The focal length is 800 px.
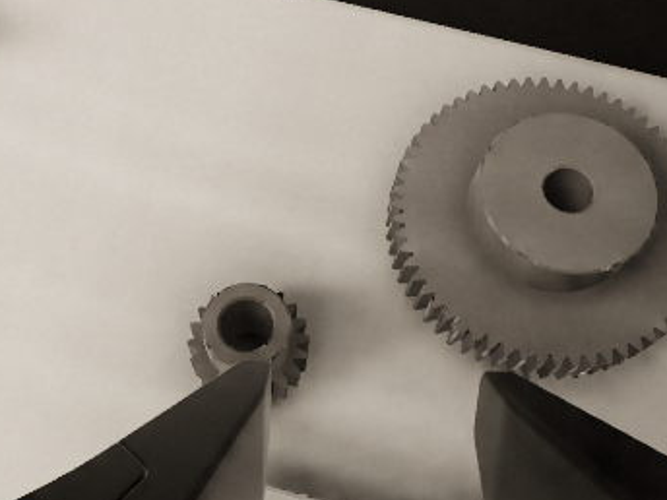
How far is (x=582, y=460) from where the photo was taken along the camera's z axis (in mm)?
77

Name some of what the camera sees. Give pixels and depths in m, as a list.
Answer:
- small grey gear (225, 320): 0.144 m
- large grey gear (495, 183): 0.152 m

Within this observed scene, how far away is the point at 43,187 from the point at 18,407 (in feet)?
0.155

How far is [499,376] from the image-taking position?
0.343 ft

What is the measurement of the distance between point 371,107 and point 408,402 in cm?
6.6

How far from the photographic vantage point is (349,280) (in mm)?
165

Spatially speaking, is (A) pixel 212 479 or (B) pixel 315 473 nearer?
(A) pixel 212 479

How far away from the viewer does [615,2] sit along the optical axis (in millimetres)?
204

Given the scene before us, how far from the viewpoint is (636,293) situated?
15.7 cm

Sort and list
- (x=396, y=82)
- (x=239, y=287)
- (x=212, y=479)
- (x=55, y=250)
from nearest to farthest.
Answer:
(x=212, y=479), (x=239, y=287), (x=55, y=250), (x=396, y=82)

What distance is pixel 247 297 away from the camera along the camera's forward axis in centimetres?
14.0

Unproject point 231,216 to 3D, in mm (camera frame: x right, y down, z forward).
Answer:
(-21, -7, 169)

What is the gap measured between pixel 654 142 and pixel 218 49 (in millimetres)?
95

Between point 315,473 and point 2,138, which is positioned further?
point 2,138

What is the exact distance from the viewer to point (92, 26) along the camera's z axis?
18.4cm

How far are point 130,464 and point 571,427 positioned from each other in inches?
1.82

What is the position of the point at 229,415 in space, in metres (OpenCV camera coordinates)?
(-0.011, 0.018, 0.084)

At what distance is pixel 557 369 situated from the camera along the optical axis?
15.2cm
